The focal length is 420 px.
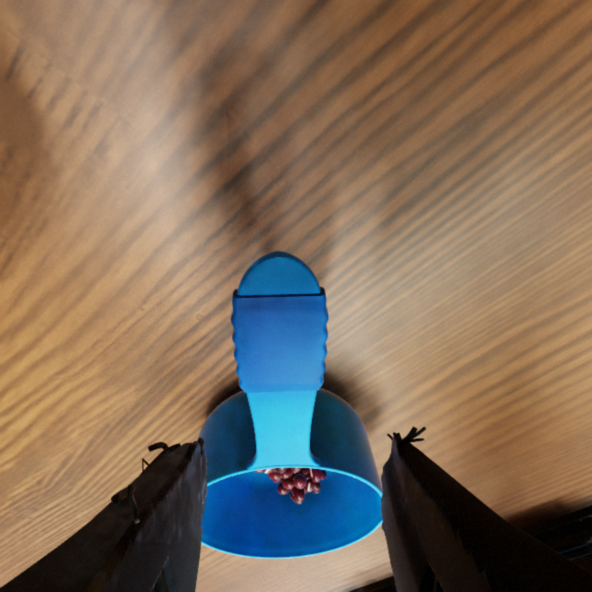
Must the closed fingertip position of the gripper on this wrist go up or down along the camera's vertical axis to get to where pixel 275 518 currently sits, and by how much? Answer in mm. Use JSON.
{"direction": "down", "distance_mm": 76}

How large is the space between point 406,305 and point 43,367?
159 mm

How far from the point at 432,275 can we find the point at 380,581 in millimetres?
340

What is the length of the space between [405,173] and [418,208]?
0.014 metres

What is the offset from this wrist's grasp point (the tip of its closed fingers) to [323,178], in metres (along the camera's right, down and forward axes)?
(0.009, -0.076, 0.039)

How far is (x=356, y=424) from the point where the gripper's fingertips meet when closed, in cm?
9.4

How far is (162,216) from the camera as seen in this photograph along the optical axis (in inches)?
5.51

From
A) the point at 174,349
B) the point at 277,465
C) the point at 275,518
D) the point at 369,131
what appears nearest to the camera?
the point at 369,131

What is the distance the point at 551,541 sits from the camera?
0.991 ft

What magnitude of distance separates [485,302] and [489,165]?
0.196 feet

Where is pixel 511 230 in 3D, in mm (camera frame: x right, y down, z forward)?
(78, -23, 150)

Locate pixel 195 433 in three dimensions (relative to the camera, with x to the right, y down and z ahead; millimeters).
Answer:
(-53, 72, 220)

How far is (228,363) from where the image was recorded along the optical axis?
187 mm

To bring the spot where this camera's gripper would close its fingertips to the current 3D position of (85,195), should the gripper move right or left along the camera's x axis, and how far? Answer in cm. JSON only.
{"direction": "left", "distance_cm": 6.8}

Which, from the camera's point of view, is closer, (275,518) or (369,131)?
(369,131)

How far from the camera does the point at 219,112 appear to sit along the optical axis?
0.394ft

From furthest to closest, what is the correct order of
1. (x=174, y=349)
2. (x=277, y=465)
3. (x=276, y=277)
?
(x=174, y=349)
(x=277, y=465)
(x=276, y=277)

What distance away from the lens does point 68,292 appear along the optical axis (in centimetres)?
15.8

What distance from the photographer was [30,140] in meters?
0.122

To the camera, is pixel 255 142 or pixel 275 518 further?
pixel 275 518

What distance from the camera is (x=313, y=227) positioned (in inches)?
5.72

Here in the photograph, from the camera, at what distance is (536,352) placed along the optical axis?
19.2 cm

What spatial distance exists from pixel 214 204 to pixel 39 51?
0.196 feet

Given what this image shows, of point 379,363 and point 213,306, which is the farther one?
point 379,363

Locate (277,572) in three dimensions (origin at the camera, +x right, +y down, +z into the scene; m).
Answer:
(-0.015, 0.233, 0.352)

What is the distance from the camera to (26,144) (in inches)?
4.85

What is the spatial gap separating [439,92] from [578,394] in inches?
7.00
